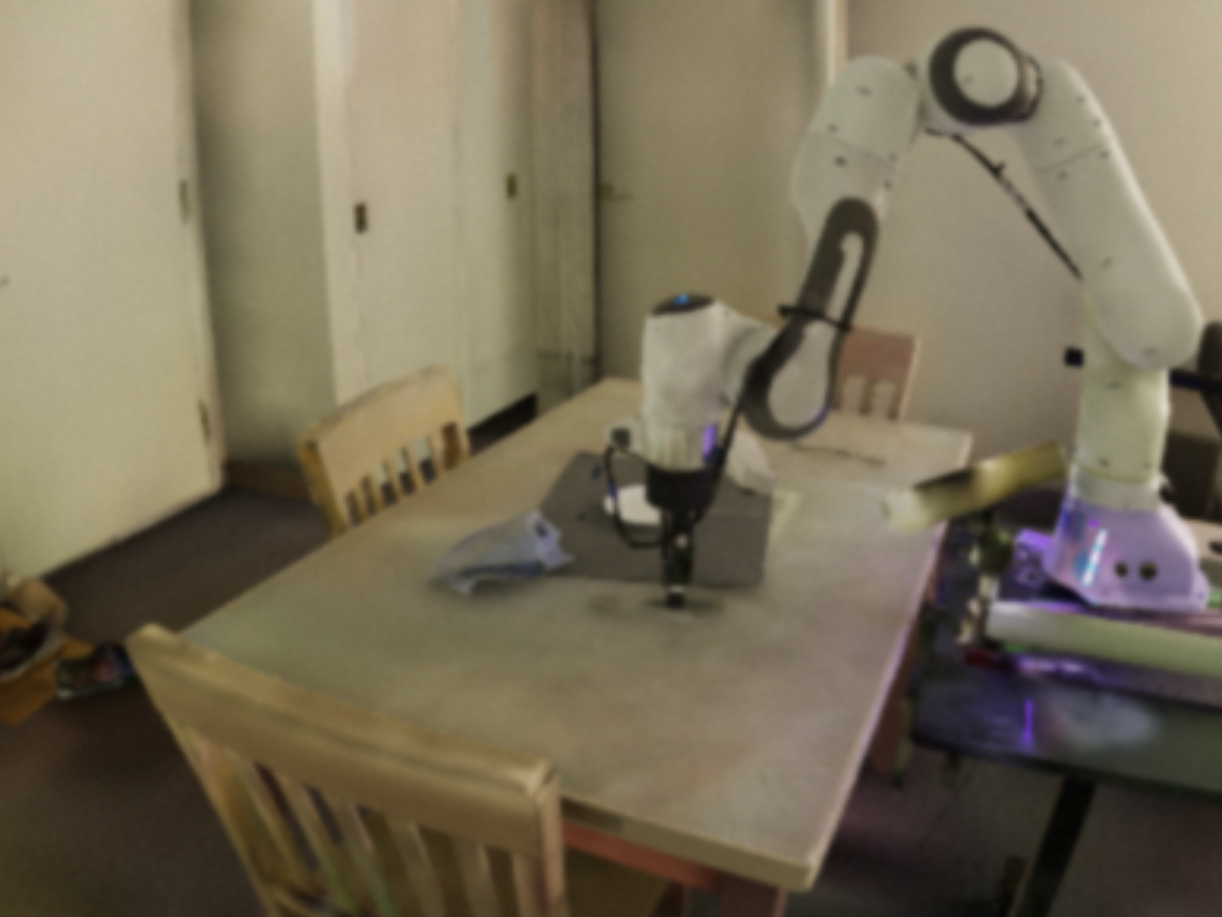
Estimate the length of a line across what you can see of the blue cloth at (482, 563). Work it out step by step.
Physical span ≈ 17.2 cm
Edges: (440, 579), (560, 534)
Span in pixels = √((560 − 440)² + (579 − 534)²) = 128 px
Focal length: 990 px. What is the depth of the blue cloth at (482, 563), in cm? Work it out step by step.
Distance from the camera = focal length × physical span / span in pixels = 990 × 17.2 / 128 = 133.0 cm
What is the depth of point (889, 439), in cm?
171.0
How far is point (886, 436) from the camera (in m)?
1.726
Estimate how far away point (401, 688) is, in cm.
101.9
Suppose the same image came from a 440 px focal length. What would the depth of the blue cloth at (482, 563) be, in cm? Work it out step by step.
Distance from the camera = focal length × physical span / span in pixels = 440 × 17.2 / 128 = 59.1 cm
